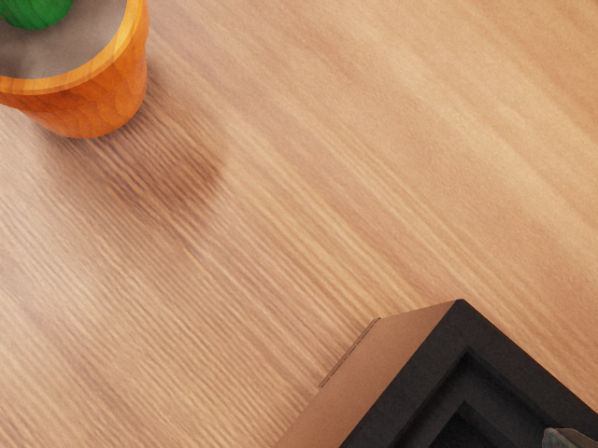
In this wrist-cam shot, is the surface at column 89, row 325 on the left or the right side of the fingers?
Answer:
The surface at column 89, row 325? left.
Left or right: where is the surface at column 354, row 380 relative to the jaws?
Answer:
Right!
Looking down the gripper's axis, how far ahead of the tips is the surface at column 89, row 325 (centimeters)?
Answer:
Close to 11.1 centimeters.
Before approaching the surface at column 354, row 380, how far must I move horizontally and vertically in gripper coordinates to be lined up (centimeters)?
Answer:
The alignment correction needed for the surface at column 354, row 380 in the tool frame is 2.3 centimeters to the right and 2.5 centimeters down.
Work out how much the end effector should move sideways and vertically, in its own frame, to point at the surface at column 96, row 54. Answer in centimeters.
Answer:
The sideways and vertical offset from the gripper's axis to the surface at column 96, row 54 is 4.3 centimeters to the left and 5.1 centimeters up.
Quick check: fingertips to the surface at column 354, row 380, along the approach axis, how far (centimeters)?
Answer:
Around 5.8 centimeters forward.
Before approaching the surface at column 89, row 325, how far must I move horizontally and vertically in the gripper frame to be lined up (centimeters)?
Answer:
Shift 5.8 centimeters to the left and 3.8 centimeters down.
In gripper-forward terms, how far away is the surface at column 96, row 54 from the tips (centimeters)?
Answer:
About 10.2 centimeters, forward only.
